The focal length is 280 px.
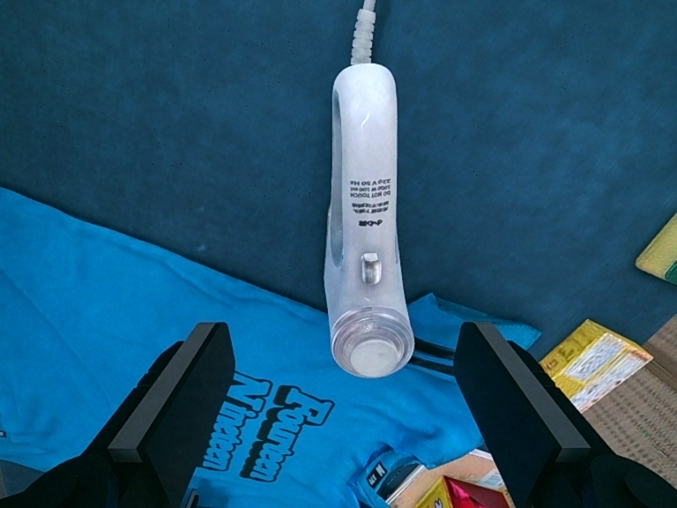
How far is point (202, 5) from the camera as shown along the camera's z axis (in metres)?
0.188

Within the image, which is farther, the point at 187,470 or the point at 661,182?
the point at 661,182

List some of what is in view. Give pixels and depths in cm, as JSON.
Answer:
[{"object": "steamer cord", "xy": [363, 33], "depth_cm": 15.7}, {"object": "white steamer", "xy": [368, 156], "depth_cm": 14.0}]

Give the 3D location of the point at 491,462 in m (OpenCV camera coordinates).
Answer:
(0.212, 0.288, 0.388)

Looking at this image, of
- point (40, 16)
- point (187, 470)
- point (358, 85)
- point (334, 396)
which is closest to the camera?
point (187, 470)

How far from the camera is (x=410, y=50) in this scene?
0.650 ft

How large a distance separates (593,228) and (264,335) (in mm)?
334

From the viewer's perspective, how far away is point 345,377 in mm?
329

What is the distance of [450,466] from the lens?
15.40 inches

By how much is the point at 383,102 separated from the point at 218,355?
0.126 metres

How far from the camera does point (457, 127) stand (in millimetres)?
219

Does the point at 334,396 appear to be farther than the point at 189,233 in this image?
Yes

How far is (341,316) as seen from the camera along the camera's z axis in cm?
18.6

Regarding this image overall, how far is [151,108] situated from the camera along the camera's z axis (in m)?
0.213

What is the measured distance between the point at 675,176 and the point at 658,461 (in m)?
0.944

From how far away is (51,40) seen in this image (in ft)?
0.642

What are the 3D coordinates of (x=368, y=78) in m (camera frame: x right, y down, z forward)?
(0.014, -0.084, 0.134)

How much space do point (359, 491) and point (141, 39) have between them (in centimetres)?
58.0
